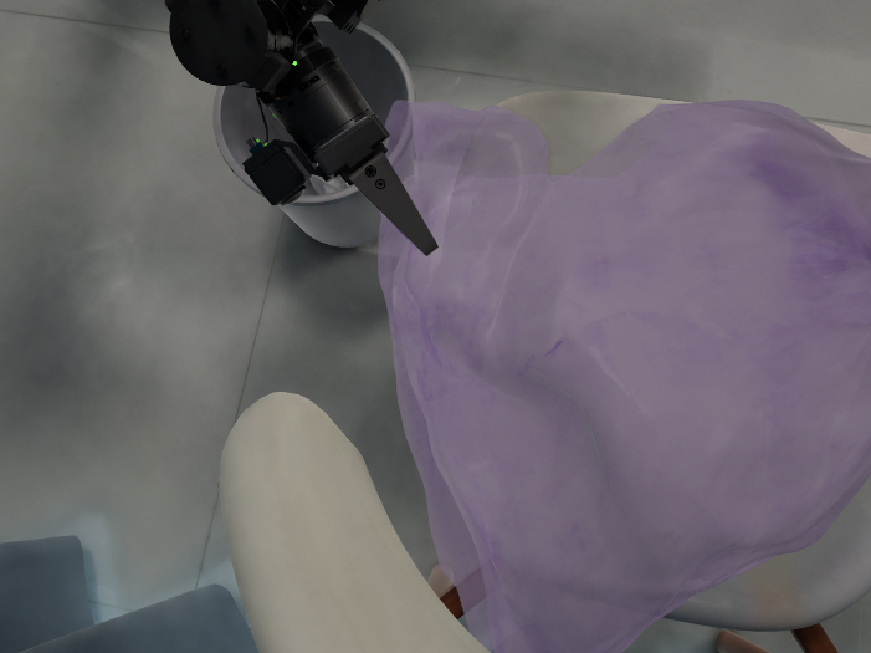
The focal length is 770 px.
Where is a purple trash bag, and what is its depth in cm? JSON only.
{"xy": [780, 336], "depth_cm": 48.7}
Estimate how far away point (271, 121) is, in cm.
98.8
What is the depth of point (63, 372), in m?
1.042
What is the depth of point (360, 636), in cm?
22.2
